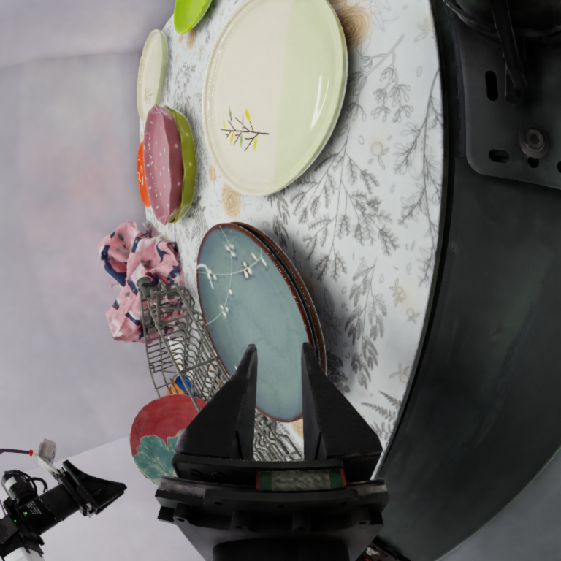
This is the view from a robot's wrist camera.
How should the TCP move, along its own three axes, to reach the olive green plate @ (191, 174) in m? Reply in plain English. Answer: Move the gripper 0.122 meters to the left, 0.116 meters up and 0.249 meters forward.
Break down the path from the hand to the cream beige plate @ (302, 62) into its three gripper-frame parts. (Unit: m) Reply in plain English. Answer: Shift 0.017 meters to the right, 0.198 meters up and 0.081 meters forward.
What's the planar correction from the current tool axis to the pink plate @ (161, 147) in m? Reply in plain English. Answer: 0.194 meters to the left and 0.168 meters up.
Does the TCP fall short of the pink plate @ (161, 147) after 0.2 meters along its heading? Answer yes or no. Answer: yes
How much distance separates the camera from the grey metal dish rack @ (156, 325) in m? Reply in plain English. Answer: 0.388 meters, roughly.
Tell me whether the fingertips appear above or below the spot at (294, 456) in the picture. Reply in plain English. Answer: The fingertips appear above the spot at (294, 456) in the picture.
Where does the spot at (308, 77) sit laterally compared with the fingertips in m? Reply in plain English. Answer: My estimate is 0.021 meters to the right.
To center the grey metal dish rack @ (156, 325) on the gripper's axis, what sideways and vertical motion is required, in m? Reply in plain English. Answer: To center the grey metal dish rack @ (156, 325) on the tool axis, the gripper moves 0.181 meters to the left and 0.093 meters down.
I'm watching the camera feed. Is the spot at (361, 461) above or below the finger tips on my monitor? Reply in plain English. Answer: The spot at (361, 461) appears below the finger tips in the image.
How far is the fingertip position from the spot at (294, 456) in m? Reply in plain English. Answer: About 0.288 meters from the spot at (294, 456).
